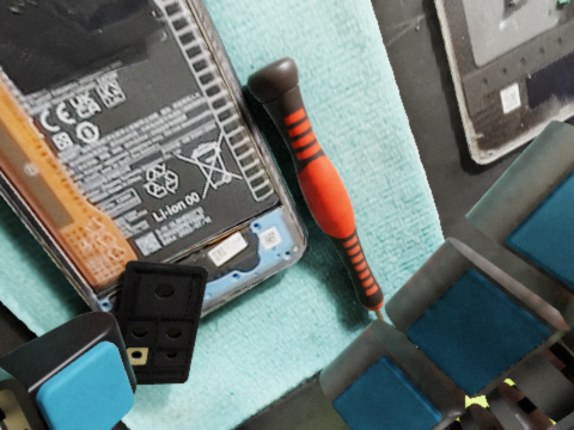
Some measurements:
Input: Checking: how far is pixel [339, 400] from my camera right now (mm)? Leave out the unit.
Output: 97
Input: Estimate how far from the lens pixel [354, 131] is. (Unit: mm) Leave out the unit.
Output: 123
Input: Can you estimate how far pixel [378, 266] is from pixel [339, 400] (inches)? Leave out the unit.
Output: 2.3
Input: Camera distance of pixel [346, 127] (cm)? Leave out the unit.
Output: 12.2
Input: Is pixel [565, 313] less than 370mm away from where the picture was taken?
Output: yes
